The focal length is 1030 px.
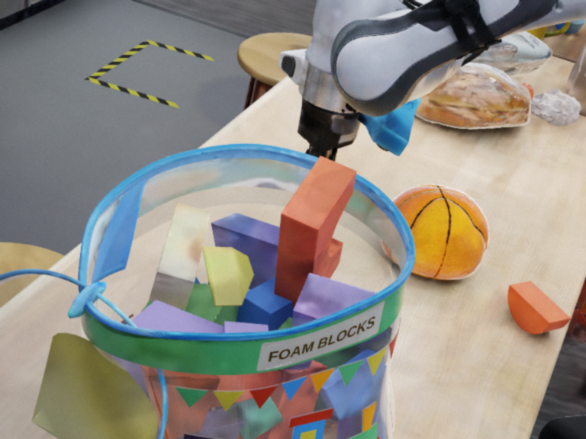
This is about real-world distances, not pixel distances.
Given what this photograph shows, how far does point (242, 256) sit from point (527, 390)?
445 mm

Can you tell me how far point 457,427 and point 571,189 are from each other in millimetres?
639

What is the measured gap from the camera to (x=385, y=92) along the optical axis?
104.3 cm

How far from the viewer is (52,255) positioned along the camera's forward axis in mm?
1797

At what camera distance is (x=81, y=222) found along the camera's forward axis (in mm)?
3052

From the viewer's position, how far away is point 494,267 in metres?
1.410

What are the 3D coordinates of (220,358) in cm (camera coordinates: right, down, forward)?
(-5.4, 10.4, 77.2)

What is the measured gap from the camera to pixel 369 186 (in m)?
0.945

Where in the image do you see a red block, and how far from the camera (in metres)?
[330,179], 0.901 metres

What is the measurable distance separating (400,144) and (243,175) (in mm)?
245

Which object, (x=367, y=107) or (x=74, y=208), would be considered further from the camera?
(x=74, y=208)

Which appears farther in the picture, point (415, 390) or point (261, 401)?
point (415, 390)

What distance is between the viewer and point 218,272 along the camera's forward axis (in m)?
0.907

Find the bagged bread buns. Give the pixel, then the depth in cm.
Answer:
(491, 101), 165.6 cm

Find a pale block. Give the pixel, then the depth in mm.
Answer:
[171,278], 914 mm

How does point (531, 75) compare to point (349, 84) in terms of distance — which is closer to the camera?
point (349, 84)

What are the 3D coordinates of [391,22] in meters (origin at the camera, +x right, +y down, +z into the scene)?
(0.098, -0.197, 1.026)

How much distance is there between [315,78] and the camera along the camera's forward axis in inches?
46.65

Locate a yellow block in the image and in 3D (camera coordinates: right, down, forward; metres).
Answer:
(227, 271), at (-0.058, 0.046, 0.911)

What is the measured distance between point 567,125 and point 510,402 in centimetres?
80.0

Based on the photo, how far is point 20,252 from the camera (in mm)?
1789
